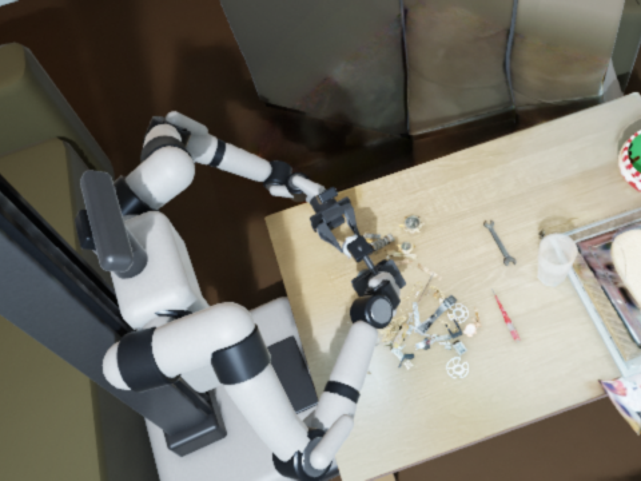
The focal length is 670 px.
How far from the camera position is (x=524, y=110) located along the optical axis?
2085 millimetres

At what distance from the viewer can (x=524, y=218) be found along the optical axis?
5.107 feet

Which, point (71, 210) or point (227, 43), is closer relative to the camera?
point (71, 210)

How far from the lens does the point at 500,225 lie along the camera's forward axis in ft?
5.113

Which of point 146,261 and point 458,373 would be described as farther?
point 458,373

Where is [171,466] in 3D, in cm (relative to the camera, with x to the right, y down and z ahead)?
(-36.1, 55.0, 163.8)

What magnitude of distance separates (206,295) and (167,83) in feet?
3.145

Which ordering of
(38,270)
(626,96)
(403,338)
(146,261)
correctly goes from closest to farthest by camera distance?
1. (38,270)
2. (146,261)
3. (403,338)
4. (626,96)

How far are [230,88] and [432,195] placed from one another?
46.63 inches

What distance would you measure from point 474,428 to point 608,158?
0.748 meters

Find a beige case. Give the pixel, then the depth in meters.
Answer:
(628, 251), 1.383 meters

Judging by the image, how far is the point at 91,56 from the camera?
9.030 ft

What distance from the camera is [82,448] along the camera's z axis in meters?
1.489

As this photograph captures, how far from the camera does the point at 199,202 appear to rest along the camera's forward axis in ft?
7.495

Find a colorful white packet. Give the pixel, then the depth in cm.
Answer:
(626, 394), 131.5 cm

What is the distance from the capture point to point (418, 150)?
2.242m

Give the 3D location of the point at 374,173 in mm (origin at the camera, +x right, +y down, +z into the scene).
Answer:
(181, -226, 2225)

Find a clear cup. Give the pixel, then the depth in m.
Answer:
(560, 249), 1.427 m

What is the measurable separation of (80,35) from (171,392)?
1971 millimetres

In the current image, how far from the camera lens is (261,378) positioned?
3.341ft
